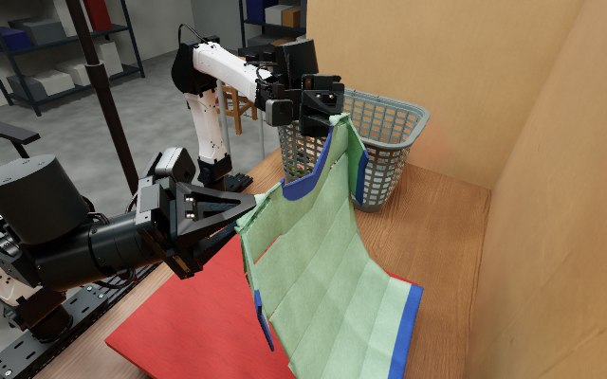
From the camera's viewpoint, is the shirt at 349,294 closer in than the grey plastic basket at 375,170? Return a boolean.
true
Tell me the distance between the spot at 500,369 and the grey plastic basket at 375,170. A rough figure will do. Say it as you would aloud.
fifty-four centimetres
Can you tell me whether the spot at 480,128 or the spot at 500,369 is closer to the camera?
the spot at 500,369
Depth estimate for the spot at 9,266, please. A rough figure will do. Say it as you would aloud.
thirty-two centimetres
